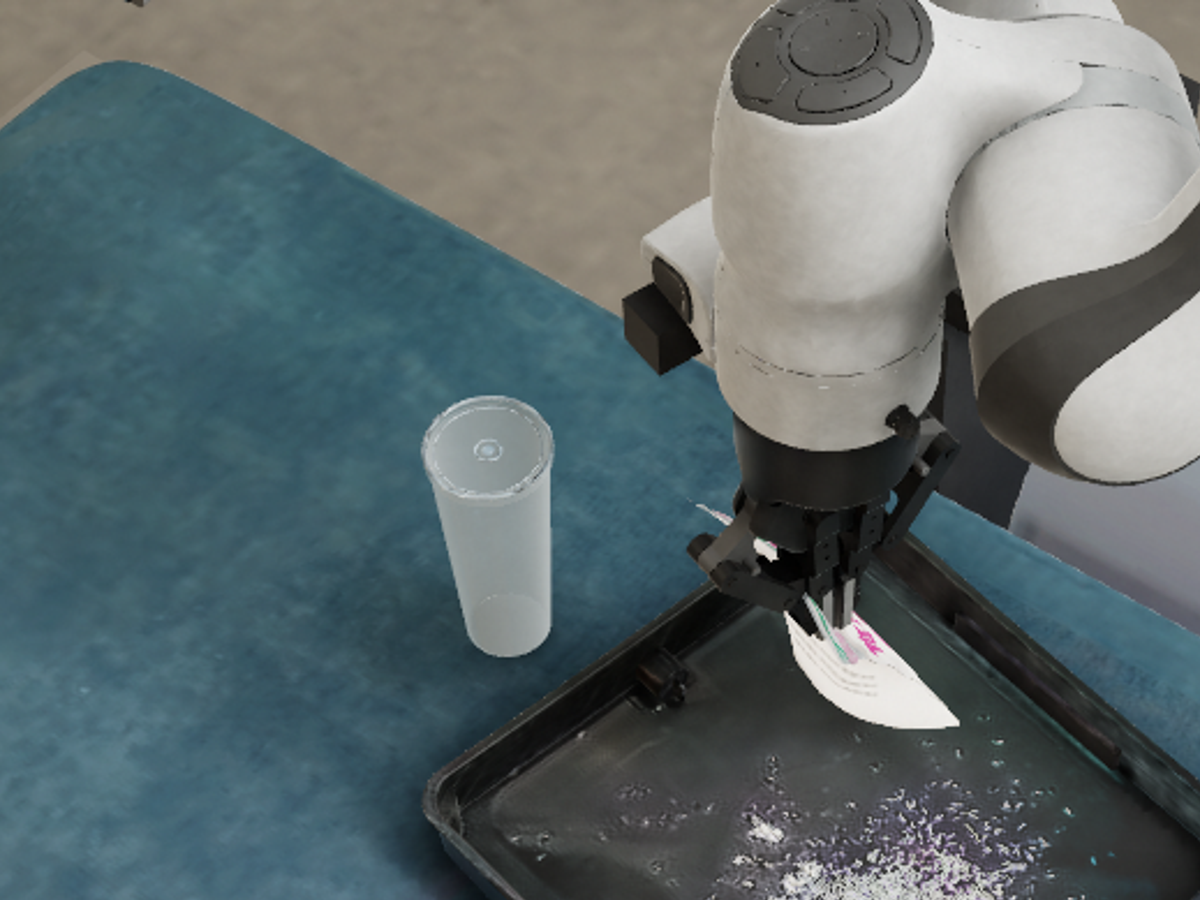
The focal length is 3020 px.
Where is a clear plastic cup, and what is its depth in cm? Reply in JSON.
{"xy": [507, 537], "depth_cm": 139.4}
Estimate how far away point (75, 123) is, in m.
1.73
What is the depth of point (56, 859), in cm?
143.5
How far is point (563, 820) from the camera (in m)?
1.42
